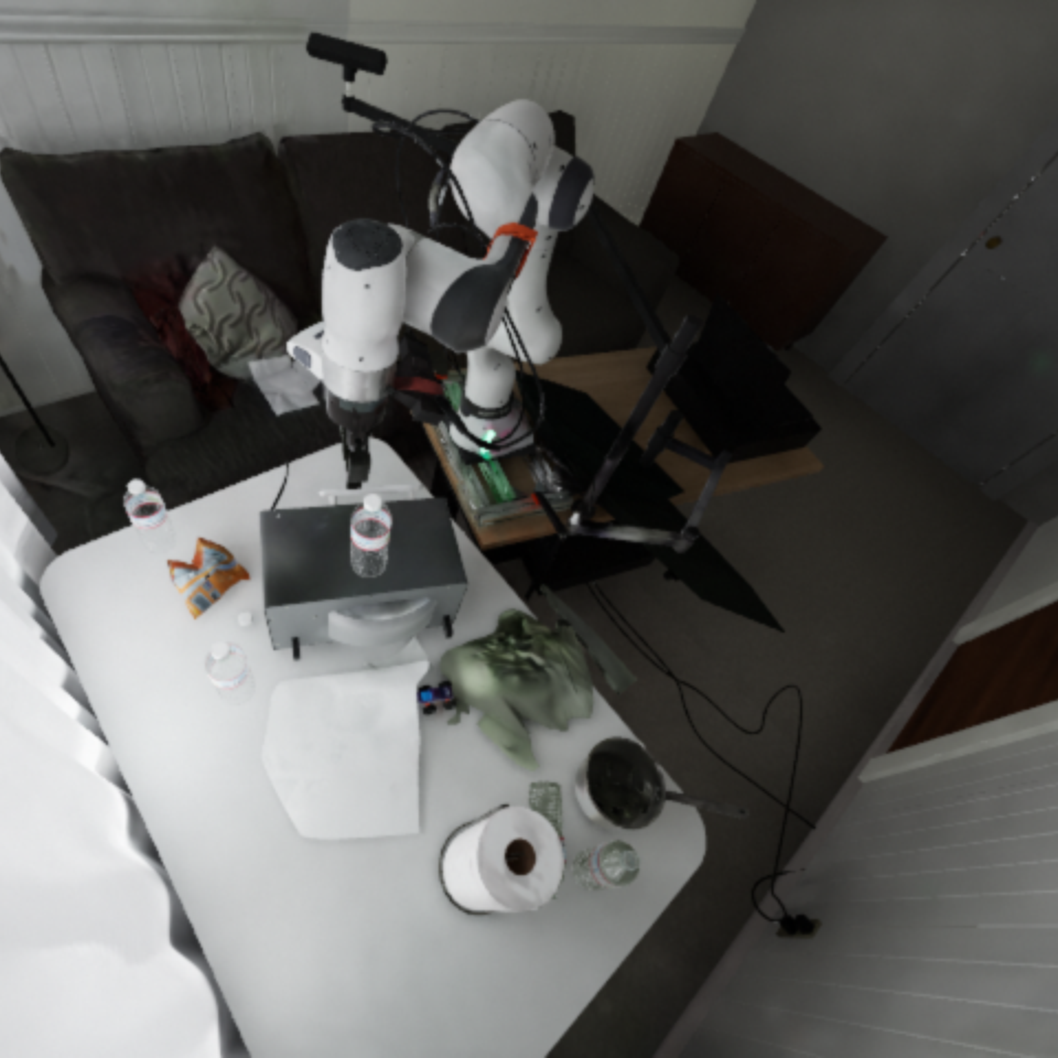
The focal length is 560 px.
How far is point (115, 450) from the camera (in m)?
2.16
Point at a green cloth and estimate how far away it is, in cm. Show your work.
Location: (543, 662)
Opposite edges: (485, 637), (567, 729)
Apparent span = sqrt((567 - 485)^2 + (729 - 637)^2) = 123 px
Physical span: about 24.6 cm
Distance = focal length * physical span / apparent span = 560 * 24.6 / 123 = 112.0 cm
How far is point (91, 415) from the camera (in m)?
2.23
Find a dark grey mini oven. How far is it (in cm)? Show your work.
Location: (430, 569)
Opposite edges: (262, 582), (460, 553)
Apparent span = sqrt((460 - 262)^2 + (582 - 553)^2) = 200 px
Physical span: about 35.4 cm
Distance = focal length * physical span / apparent span = 560 * 35.4 / 200 = 99.1 cm
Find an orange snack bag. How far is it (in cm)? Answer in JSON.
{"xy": [201, 587], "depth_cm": 109.9}
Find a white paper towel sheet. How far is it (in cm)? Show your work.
Location: (340, 721)
Opposite edges: (267, 728), (418, 743)
Apparent span = sqrt((418 - 267)^2 + (743 - 728)^2) = 152 px
Physical span: about 27.5 cm
Distance = focal length * physical span / apparent span = 560 * 27.5 / 152 = 101.3 cm
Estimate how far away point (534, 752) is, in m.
1.09
